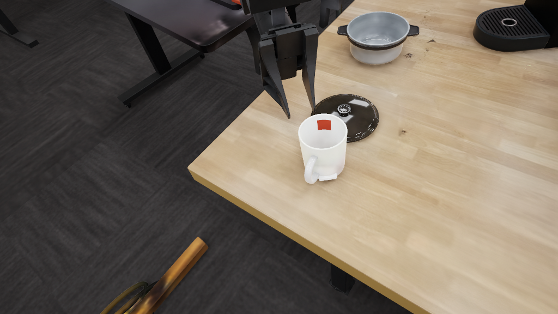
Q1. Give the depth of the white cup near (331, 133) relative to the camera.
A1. That's 537 millimeters.

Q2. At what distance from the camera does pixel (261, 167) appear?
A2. Somewhere near 570 millimeters.

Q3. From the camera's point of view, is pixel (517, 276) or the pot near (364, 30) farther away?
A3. Farther: the pot near (364, 30)

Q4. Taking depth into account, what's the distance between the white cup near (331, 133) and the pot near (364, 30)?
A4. Looks like 334 millimeters.

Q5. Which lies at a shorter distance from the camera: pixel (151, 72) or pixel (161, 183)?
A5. Pixel (161, 183).

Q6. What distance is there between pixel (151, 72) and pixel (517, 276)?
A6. approx 2092 millimeters

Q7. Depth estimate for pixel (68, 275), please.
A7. 1280 millimeters.

